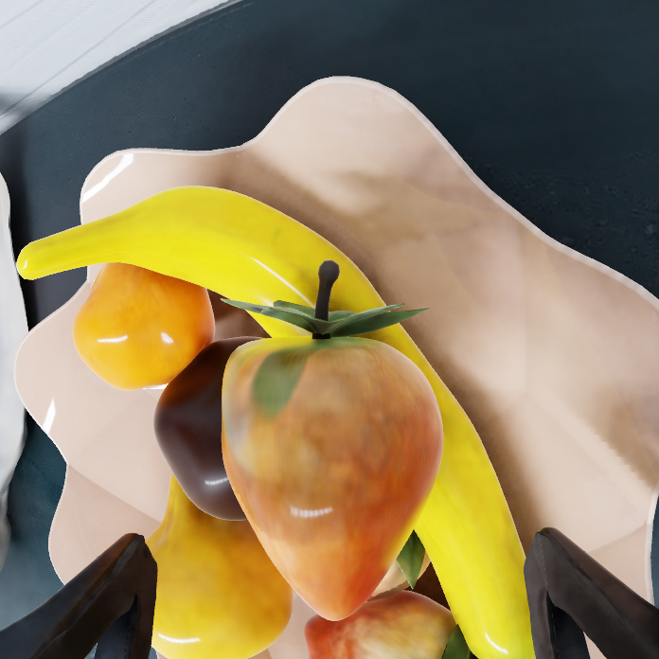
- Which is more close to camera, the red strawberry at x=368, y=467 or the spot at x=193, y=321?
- the red strawberry at x=368, y=467
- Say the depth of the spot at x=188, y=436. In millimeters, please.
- 142mm
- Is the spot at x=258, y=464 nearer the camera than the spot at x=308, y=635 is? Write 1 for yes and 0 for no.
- 1
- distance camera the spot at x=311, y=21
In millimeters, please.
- 190mm
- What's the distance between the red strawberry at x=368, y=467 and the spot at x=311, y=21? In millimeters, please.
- 191mm
